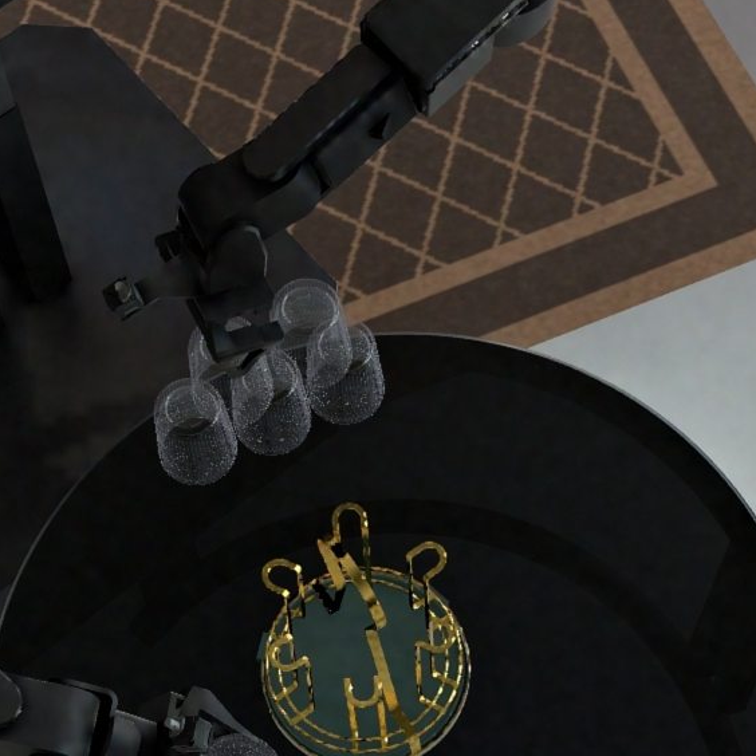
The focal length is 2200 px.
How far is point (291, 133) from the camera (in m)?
1.83
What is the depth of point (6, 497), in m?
2.41
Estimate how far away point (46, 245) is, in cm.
245.2
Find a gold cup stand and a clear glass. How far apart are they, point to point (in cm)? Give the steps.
Gold cup stand: at (404, 656), depth ≈ 209.1 cm
Clear glass: at (315, 345), depth ≈ 205.7 cm
Difference across the image ≈ 30.8 cm
Depth difference = 209.1 − 205.7 = 3.4 cm
Total distance = √(difference across the image² + depth difference²) = √(30.8² + 3.4²) = 31.0 cm
